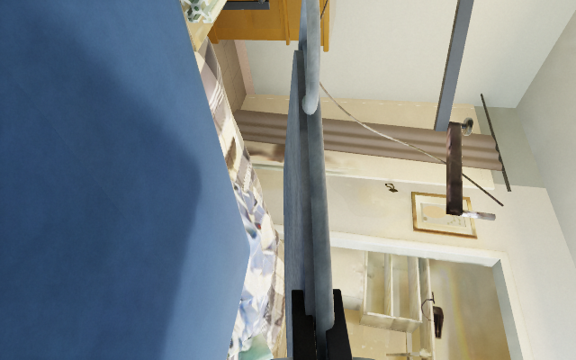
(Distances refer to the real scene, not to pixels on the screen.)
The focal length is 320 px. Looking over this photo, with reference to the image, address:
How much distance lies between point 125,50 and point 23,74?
7.3 centimetres

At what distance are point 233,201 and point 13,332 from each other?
31.0 centimetres

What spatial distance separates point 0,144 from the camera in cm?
12.8

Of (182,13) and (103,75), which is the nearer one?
(103,75)

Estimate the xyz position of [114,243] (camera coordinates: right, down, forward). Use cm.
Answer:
(-11.0, 4.0, 20.0)

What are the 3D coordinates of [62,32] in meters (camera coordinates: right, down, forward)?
(-0.109, -0.071, 0.153)

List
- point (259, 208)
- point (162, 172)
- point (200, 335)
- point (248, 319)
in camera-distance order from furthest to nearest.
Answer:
point (259, 208)
point (248, 319)
point (200, 335)
point (162, 172)

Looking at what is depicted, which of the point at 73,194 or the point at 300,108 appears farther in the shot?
the point at 73,194

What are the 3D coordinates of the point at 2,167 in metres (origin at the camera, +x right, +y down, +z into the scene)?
(-0.117, -0.005, 0.129)

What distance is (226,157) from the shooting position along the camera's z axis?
2.632 feet

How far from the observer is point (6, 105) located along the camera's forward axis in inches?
5.09

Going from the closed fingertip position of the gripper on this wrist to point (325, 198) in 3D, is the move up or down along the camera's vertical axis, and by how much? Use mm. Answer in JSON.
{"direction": "up", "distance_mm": 43}

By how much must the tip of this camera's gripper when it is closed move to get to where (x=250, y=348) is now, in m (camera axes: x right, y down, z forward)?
(-0.146, 0.565, 1.028)

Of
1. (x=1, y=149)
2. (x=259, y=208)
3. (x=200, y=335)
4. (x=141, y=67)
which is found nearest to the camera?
(x=1, y=149)

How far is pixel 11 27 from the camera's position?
129 millimetres

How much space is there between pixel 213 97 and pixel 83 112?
1.812ft

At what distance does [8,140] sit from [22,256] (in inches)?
2.01

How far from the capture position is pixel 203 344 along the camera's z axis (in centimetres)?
36.4

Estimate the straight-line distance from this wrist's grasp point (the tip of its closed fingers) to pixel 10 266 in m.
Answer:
0.130

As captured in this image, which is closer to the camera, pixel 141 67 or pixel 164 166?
pixel 141 67

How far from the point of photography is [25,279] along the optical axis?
0.467ft

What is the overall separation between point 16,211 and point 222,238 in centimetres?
27.7

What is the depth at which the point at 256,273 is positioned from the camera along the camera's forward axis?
3.437 feet

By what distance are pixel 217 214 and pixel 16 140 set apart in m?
0.254

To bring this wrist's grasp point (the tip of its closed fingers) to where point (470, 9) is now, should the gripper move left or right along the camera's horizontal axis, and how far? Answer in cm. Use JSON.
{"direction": "right", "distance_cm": 32.7}

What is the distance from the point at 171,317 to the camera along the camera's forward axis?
0.925 feet

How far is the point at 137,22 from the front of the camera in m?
0.208
